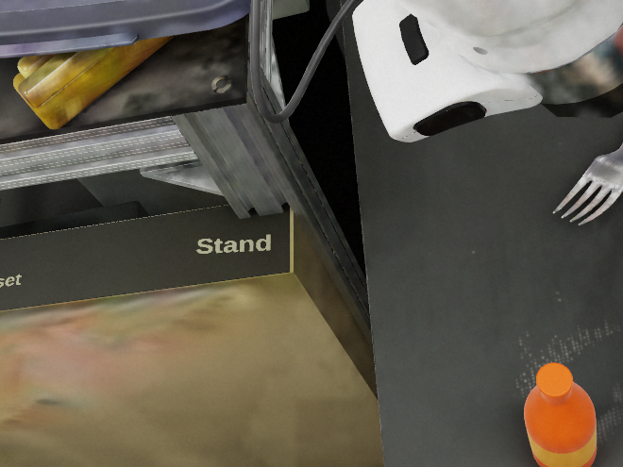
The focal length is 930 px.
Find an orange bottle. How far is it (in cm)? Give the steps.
Location: (564, 432)
Edge pixels: (525, 426), (595, 414)
Span in the image = √((595 − 525)² + (426 − 414)²) = 71 px
Physical span ≈ 3.2 cm
Distance from the camera = focal length × physical span ÷ span in the image = 930 × 3.2 ÷ 71 = 41.9 cm
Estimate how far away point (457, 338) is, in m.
0.533
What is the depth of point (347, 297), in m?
0.812
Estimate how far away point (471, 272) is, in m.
0.551
